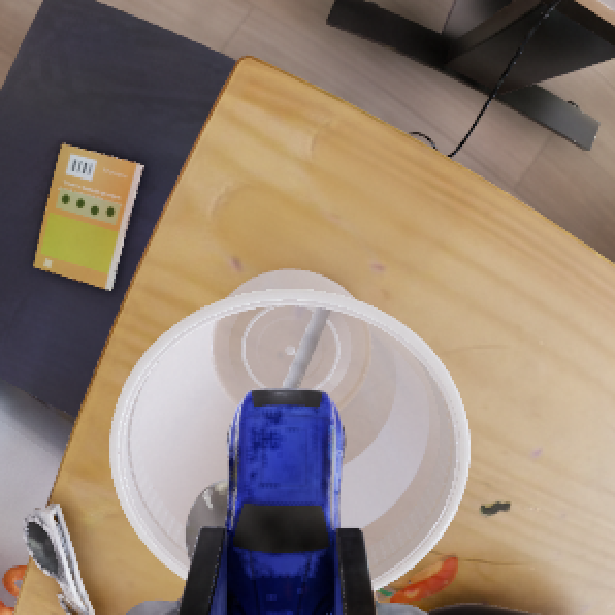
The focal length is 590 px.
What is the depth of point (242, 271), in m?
0.303
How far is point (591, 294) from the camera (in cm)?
30.9
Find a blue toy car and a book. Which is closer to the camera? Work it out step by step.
Blue toy car: pixel (289, 448), depth ≈ 14.7 cm
Book: pixel (85, 182), depth ≈ 78.6 cm
Depths: 14.7 < 78.6
Answer: blue toy car
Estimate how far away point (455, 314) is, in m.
0.311
